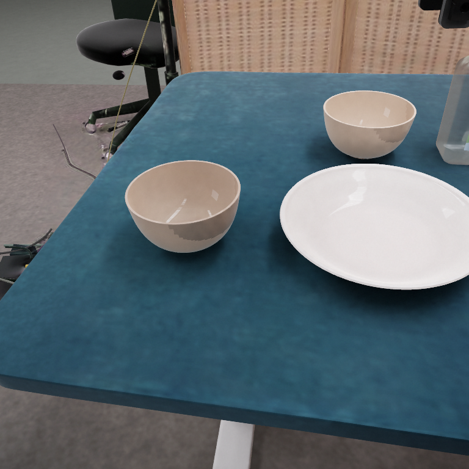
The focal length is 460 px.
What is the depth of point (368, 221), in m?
0.50
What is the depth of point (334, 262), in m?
0.45
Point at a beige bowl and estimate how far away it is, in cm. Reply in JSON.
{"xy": [204, 212], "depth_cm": 52.5}
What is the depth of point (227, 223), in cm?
45.5
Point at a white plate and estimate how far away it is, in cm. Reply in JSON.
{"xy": [356, 204], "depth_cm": 52.8}
